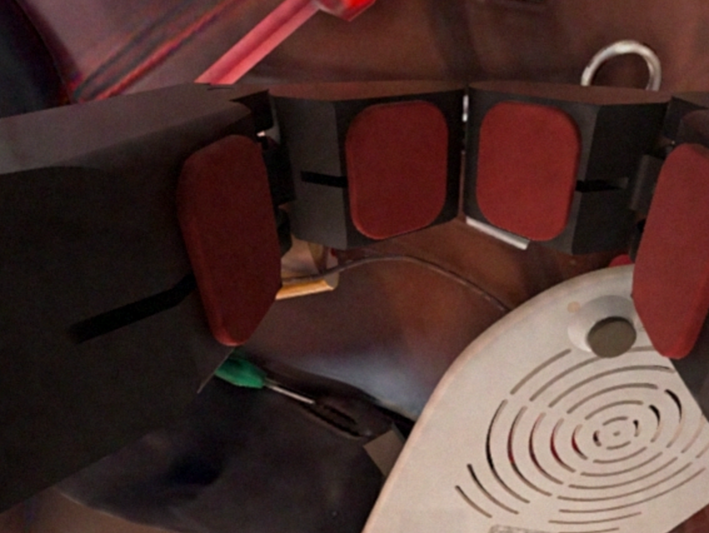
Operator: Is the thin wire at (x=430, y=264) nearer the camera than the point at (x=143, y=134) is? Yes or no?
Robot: No
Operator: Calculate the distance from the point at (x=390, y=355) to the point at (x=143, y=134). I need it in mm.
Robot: 166 mm
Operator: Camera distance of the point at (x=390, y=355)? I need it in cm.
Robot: 21.4 cm
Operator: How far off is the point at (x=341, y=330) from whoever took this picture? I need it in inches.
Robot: 8.4 in
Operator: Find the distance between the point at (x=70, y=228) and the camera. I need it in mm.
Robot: 58 mm
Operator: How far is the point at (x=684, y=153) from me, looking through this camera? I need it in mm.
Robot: 65 mm
